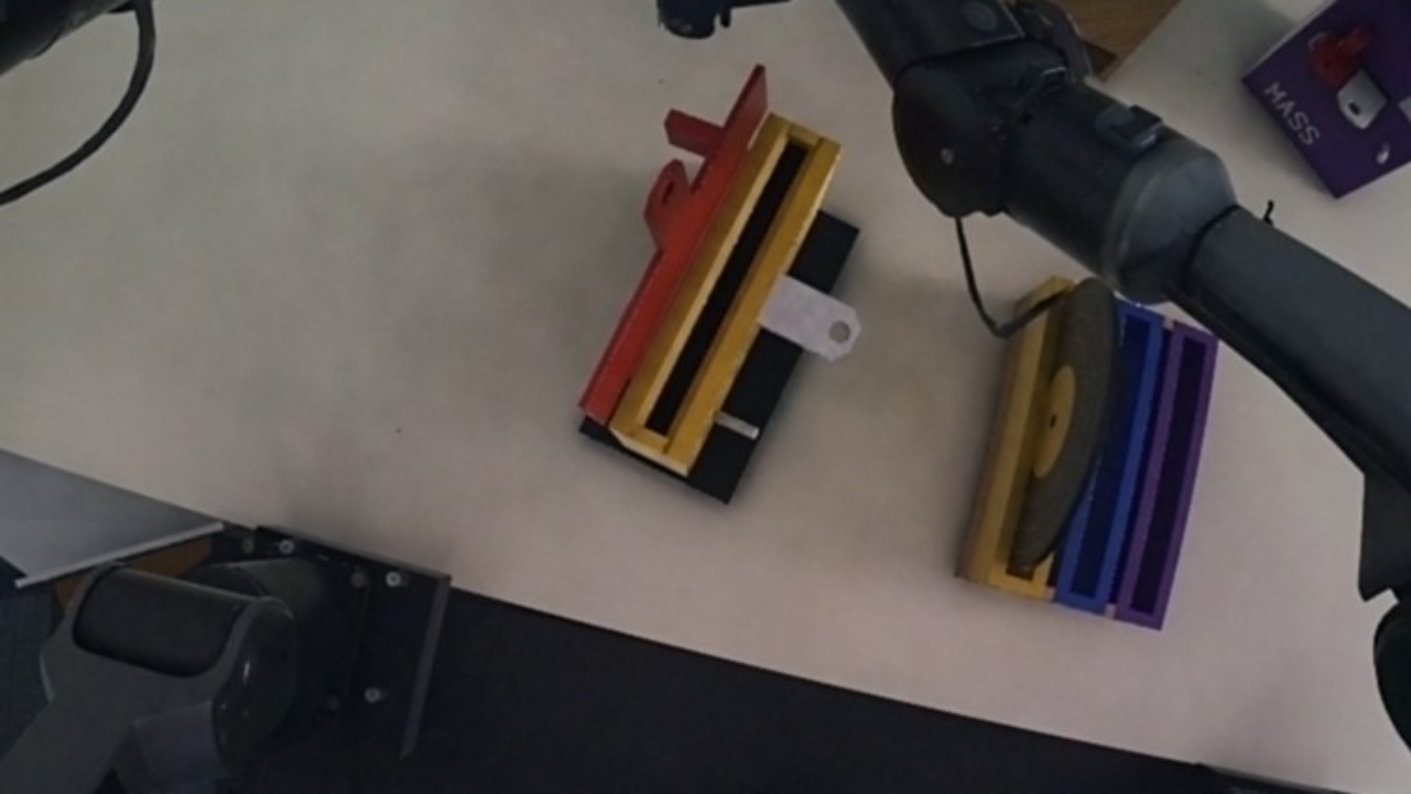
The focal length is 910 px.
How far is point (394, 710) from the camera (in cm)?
48.4
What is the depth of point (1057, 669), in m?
0.498
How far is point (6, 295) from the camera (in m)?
0.524
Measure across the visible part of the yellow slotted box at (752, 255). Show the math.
Physical size: about 18.5 cm
Edges: (683, 483), (793, 122)
Apparent size = sqrt((793 - 683)^2 + (483 - 122)^2) = 377 px
